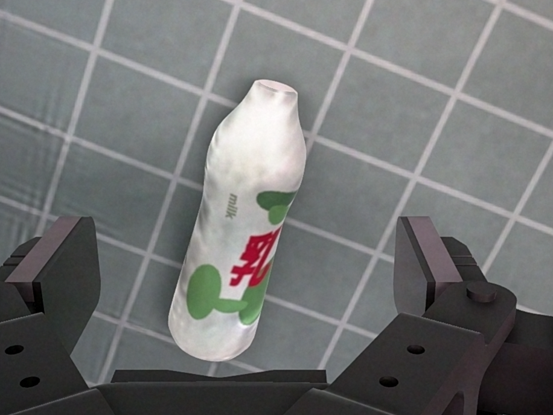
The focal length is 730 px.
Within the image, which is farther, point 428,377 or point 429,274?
point 429,274

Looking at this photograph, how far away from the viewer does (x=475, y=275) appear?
0.143 metres

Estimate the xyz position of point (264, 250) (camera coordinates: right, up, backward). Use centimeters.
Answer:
(-0.5, -1.7, -28.9)

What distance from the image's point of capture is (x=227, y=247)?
0.931 feet

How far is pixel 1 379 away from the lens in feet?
0.305

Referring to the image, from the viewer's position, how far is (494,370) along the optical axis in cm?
12.2

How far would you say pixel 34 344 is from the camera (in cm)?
10.1

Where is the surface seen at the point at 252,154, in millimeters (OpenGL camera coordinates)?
(-9, 20, -269)

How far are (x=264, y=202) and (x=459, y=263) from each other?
13.5 centimetres

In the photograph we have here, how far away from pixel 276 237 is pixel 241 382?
0.623ft

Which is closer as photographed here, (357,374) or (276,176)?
(357,374)

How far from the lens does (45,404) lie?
8.5 cm

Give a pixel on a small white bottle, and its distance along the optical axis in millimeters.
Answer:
(248, 209), 277 millimeters

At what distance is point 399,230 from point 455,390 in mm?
69

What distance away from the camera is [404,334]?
0.102 metres

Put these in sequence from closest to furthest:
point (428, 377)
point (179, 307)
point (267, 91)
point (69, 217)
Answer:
point (428, 377)
point (69, 217)
point (267, 91)
point (179, 307)

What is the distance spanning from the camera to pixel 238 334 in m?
0.300

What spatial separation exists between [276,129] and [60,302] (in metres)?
0.142
